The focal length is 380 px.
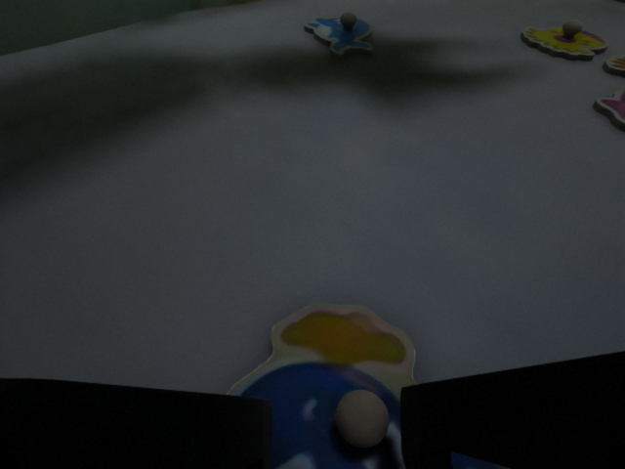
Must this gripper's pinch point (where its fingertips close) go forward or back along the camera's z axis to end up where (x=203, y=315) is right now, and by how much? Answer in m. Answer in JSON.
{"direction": "forward", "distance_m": 0.038}

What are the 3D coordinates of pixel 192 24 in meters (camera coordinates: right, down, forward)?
(-0.094, -0.165, 0.298)

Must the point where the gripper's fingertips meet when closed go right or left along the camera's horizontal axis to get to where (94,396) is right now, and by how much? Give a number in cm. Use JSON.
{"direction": "left", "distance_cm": 1.7}

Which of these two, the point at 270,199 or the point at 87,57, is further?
the point at 87,57

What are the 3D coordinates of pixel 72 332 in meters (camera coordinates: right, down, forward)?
(-0.075, 0.031, 0.118)

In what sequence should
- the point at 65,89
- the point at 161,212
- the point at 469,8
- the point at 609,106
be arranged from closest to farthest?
the point at 161,212
the point at 609,106
the point at 65,89
the point at 469,8

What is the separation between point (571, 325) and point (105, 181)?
0.623ft

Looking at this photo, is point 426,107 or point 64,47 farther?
point 64,47

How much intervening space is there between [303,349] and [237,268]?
41 mm

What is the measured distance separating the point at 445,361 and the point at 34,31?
1.107 feet

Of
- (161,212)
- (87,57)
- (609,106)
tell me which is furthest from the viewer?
(87,57)

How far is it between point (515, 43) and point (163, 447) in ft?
1.117

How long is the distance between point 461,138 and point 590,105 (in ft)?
0.298

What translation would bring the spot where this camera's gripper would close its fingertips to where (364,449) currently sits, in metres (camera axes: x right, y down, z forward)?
(0.007, 0.010, 0.007)

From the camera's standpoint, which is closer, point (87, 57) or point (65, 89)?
point (65, 89)

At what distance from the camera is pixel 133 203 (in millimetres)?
159

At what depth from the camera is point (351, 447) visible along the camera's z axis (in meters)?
0.092

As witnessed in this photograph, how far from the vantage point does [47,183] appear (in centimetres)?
16.8

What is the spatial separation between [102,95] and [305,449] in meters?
0.227

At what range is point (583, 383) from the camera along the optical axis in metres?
0.031

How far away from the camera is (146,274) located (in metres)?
0.134

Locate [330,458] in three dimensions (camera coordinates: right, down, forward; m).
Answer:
(0.004, 0.054, 0.091)

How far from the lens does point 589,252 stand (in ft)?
0.462

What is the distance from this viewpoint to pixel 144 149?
0.186 m

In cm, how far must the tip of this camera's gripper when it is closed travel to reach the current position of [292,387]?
2.1

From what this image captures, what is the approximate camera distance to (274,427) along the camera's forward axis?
3.75 inches

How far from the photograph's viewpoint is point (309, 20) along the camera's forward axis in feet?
1.039
